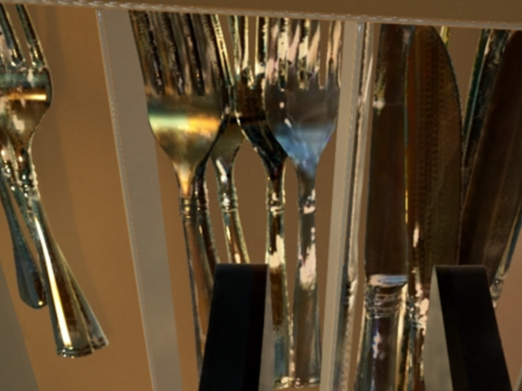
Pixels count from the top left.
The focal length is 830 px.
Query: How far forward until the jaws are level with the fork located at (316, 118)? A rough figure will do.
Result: 6 in.
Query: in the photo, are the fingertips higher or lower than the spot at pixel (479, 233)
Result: Lower.
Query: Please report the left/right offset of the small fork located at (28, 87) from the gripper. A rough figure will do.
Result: 4 in left.
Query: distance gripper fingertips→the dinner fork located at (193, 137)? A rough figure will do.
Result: 7 in.
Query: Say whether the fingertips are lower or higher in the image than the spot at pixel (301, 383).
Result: Higher.
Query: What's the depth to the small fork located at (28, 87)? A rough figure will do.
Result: 11 in.
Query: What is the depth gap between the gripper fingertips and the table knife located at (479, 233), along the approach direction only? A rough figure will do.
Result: 6 in.
